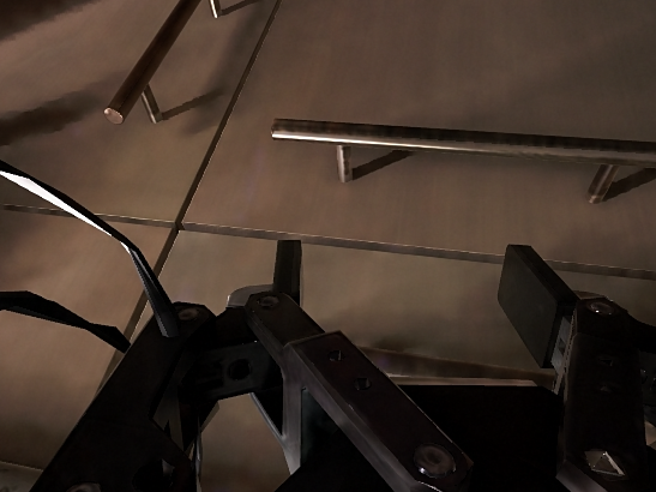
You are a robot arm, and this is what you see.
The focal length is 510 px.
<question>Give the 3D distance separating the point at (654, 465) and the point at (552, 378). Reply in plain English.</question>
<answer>The straight-line distance between the point at (654, 465) and the point at (552, 378) is 92 mm.</answer>
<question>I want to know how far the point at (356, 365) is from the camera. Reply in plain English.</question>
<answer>The point at (356, 365) sits 93 mm from the camera.</answer>
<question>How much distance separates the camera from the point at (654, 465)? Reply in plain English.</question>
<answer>The image puts the point at (654, 465) at a depth of 86 mm.</answer>
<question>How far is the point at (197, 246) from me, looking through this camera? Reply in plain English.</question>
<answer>The distance between the camera and the point at (197, 246) comes out to 267 mm.</answer>
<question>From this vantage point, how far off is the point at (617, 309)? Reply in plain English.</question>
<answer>The point at (617, 309) is at a depth of 124 mm.</answer>
